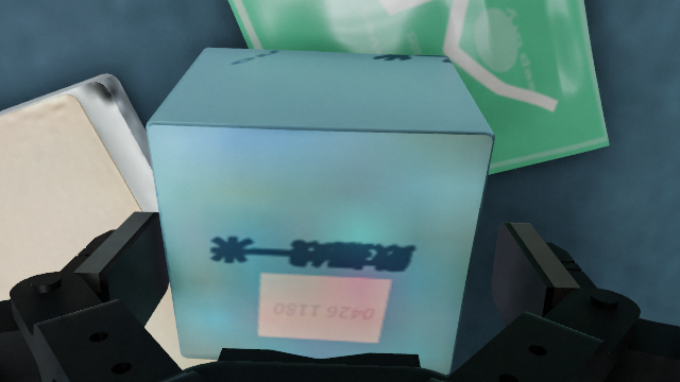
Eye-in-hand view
- between the spot at (392, 79) and the spot at (51, 371) which is further from camera
A. the spot at (392, 79)
B. the spot at (51, 371)
- A.
- between the light blue box at pixel (256, 196) and the spot at (523, 131) which is further from camera
A. the spot at (523, 131)
B. the light blue box at pixel (256, 196)
- A.
- between the spot at (11, 174) and the spot at (483, 307) which is further from camera
A. the spot at (11, 174)
B. the spot at (483, 307)
- B.
- Distance of the spot at (523, 131) relative to the light blue box at pixel (256, 196)?
A. 99 mm
B. 56 mm
- A.
- Find the depth of the spot at (536, 188).
A. 204 mm
B. 397 mm
- A.
- What's the camera's distance to the spot at (88, 192)?
A. 195 mm
B. 95 mm
C. 401 mm
D. 46 mm
- A.
- How far do you reckon the spot at (11, 174) is from the spot at (536, 188)?
A. 179 mm
B. 103 mm
- A.
